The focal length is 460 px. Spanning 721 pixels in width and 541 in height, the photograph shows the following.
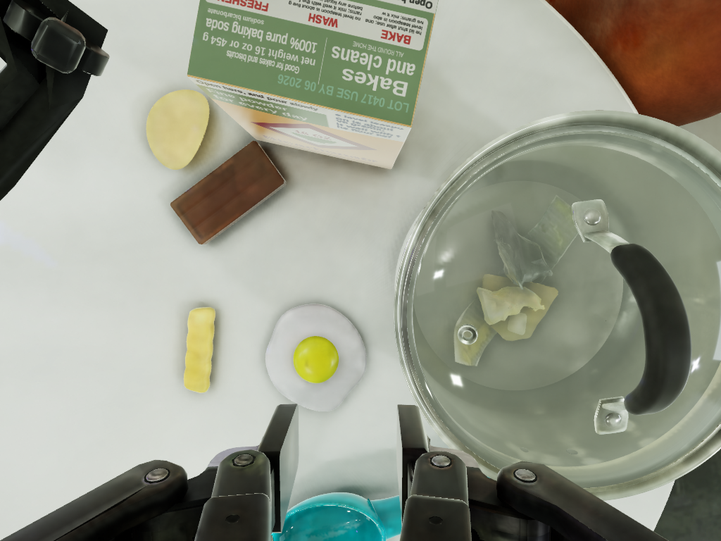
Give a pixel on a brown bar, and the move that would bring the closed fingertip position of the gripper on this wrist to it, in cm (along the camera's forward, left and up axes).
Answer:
(226, 207), offset (13.3, 8.0, 9.4)

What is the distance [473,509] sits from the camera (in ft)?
0.33

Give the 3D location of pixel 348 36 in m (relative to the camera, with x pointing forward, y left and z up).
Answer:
(0.176, 0.004, 0.090)

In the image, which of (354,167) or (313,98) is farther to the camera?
(354,167)

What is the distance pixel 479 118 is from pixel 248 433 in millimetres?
259

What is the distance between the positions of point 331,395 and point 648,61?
28.6 cm

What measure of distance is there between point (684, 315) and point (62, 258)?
0.34m

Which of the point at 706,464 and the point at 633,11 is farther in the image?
the point at 706,464

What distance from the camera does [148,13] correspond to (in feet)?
0.95

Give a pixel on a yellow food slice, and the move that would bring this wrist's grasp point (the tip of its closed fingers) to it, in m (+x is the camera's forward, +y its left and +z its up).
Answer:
[186,123], offset (0.130, 0.104, 0.145)

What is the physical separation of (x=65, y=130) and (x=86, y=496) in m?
0.28

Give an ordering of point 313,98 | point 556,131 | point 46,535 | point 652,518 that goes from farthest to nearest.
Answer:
point 652,518 → point 556,131 → point 313,98 → point 46,535

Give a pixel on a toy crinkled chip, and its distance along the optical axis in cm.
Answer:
(194, 373), 29.8 cm

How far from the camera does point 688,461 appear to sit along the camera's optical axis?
21.2cm

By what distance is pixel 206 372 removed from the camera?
29.9cm

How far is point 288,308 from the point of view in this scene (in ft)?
1.00

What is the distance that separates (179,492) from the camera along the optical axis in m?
0.10

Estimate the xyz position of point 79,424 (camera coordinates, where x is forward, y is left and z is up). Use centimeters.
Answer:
(31.1, 19.0, -10.4)

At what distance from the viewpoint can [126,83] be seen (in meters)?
0.29

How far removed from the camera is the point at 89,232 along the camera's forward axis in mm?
300

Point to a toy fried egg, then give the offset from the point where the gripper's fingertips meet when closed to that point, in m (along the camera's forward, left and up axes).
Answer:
(315, 370), offset (0.142, 0.025, -0.011)

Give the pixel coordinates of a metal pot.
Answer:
(713,156)
